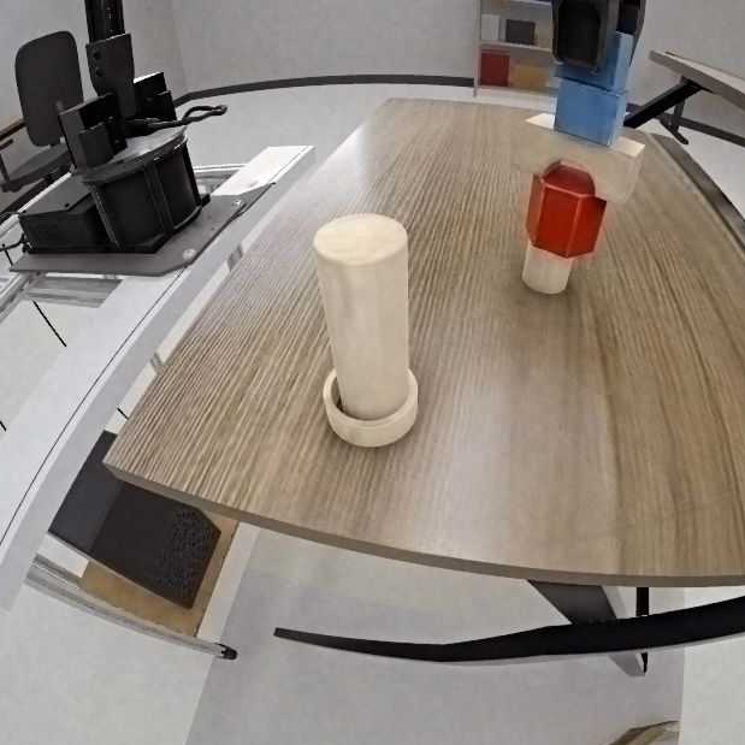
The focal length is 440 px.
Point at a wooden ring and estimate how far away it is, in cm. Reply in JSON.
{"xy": [400, 427], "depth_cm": 17.9}
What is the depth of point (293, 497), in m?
0.168
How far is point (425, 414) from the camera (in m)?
0.194
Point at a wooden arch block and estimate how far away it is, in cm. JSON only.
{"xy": [536, 139], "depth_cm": 19.4}
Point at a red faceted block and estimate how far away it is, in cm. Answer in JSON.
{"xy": [577, 218], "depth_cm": 20.4}
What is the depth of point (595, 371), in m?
0.208
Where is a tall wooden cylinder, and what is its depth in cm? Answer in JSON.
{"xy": [371, 309], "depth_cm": 13.4}
